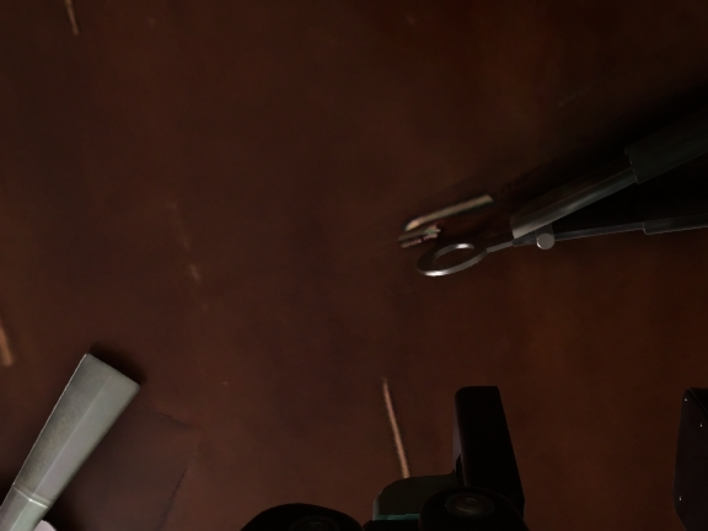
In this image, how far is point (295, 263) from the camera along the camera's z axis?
1.046 feet

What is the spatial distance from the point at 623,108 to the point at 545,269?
0.053 m

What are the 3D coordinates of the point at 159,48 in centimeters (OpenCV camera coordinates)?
(-5.6, -6.2, 29.7)

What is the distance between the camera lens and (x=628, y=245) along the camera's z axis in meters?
0.308

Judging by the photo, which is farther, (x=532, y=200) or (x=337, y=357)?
(x=337, y=357)

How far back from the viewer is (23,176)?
31.5 centimetres

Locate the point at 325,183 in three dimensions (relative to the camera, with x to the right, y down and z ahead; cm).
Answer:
(-0.9, -2.4, 30.8)

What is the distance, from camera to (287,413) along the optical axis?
339mm

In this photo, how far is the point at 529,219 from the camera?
0.948ft

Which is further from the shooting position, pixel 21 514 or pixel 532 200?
pixel 21 514

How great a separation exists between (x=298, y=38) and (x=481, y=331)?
0.105m

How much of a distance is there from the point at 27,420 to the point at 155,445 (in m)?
0.044

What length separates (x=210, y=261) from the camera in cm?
32.1

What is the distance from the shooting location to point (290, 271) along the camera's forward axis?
320 millimetres

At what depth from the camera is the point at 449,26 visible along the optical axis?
28.8 cm

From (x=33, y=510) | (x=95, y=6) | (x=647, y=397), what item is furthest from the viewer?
(x=33, y=510)

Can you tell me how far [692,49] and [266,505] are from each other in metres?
0.199

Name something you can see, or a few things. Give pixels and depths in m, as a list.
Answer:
- metal utensil (32, 492): 0.350 m
